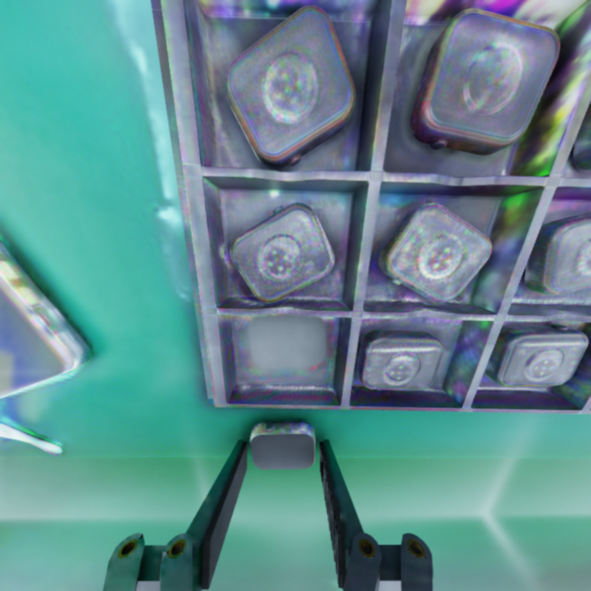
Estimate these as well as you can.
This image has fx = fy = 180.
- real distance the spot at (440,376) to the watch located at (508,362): 36 mm.
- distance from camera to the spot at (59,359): 113 mm.
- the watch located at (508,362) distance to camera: 112 mm.
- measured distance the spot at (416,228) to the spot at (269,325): 94 mm.
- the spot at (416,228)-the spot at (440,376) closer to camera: The spot at (416,228).
